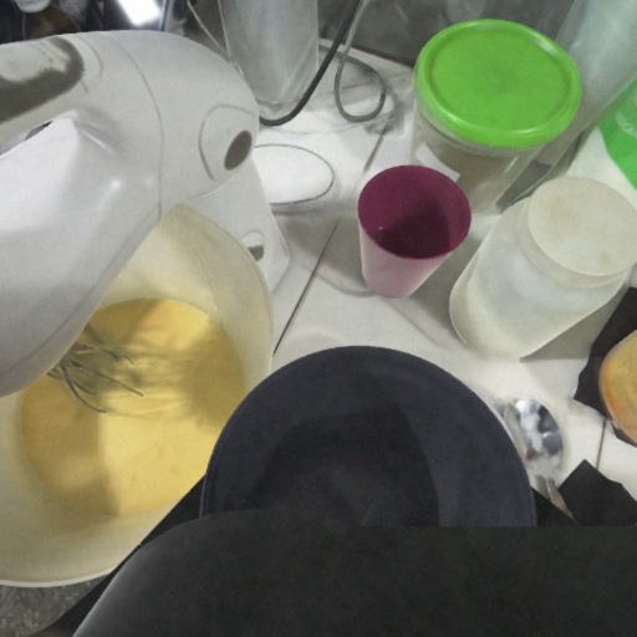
Which is further off, the surface at x=591, y=25 or the white stand mixer at x=98, y=209?

the surface at x=591, y=25

Taking depth into account, what's the distance between the white plastic jar at x=516, y=320 and the surface at x=365, y=399? Give it in centimetres. Round it.

23 cm

The maroon cup at x=393, y=264 is it farther from camera than the surface at x=396, y=210?

nope

Straight-line distance, the maroon cup at x=393, y=264 to the surface at x=591, y=25? Give it in centimetres. Round it.

27 cm

